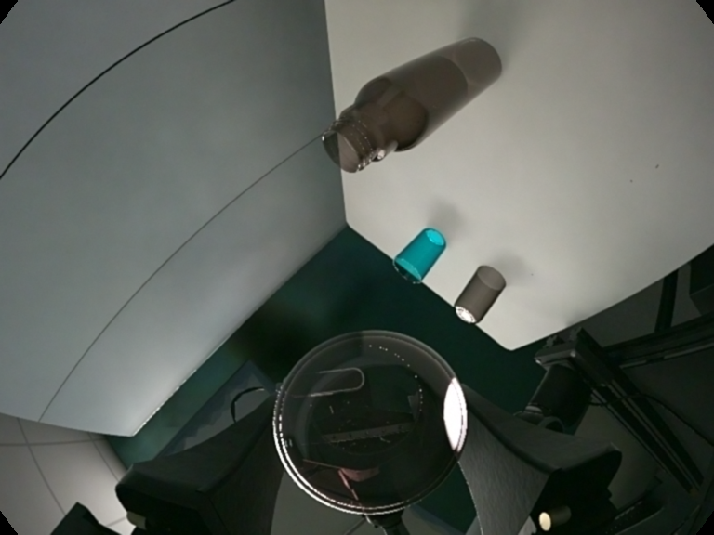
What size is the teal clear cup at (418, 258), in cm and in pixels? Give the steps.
Real span ≈ 11.8 cm
Edges: (401, 275), (442, 235)
Apparent span = √((442 − 401)² + (275 − 235)²) = 57 px
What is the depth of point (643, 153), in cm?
18.6
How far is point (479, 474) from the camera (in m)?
0.074
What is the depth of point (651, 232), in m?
0.229
